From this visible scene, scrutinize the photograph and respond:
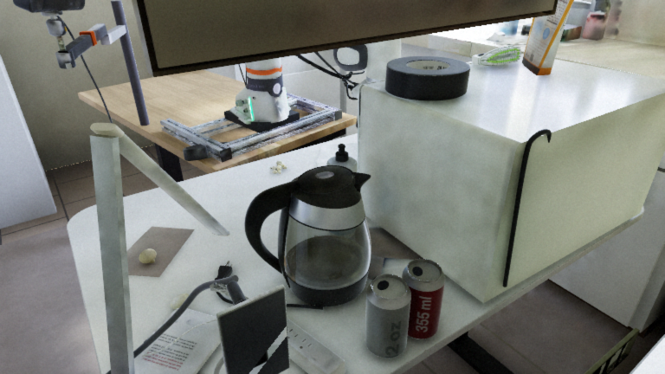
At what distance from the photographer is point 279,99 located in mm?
1408

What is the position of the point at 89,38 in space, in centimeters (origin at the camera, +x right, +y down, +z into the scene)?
(-55.8, -34.1, 99.5)

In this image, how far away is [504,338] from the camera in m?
1.646

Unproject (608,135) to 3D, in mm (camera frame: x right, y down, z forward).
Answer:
(476, -89, 746)

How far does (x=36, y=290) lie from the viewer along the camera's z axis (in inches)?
75.50

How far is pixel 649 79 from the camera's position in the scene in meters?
0.880

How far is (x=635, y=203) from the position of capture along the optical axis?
3.131 ft

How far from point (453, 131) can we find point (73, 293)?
187.3 cm

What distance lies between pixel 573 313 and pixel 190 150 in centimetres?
159.5

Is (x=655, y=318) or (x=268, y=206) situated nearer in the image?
(x=268, y=206)

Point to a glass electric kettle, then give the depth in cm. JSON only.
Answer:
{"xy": [312, 231], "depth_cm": 69.8}

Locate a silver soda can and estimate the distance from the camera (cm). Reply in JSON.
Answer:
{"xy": [385, 323], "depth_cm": 62.7}

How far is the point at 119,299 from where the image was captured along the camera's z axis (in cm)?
53.5

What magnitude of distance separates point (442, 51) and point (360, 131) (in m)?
1.268

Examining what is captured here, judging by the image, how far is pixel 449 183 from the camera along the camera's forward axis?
740 millimetres

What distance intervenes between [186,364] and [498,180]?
544 millimetres

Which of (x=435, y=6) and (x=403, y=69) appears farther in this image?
(x=403, y=69)

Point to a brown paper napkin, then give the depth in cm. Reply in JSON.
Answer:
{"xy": [164, 245], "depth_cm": 93.3}

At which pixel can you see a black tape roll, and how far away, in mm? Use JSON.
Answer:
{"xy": [405, 71], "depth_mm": 782}

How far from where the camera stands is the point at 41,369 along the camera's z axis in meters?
1.554

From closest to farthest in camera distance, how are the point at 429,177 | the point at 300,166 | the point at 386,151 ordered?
the point at 429,177
the point at 386,151
the point at 300,166
